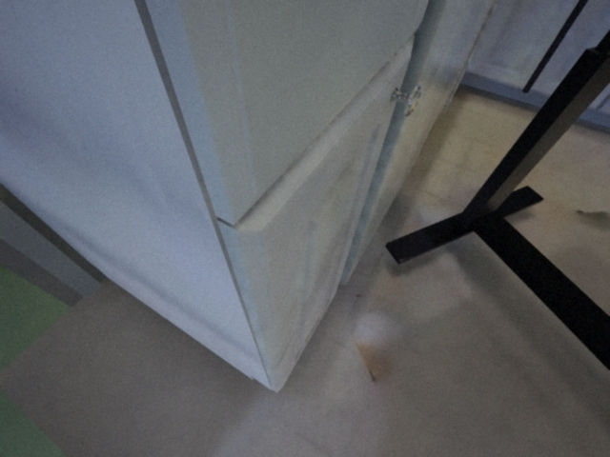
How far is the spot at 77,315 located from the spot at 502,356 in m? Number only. 1.157
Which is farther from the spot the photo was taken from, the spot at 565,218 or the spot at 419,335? spot at 565,218
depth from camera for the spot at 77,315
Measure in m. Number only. 0.803
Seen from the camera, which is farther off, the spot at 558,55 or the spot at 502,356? spot at 558,55
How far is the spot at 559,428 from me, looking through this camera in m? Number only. 0.697
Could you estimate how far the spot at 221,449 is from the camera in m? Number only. 0.646
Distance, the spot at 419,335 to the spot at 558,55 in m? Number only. 1.413
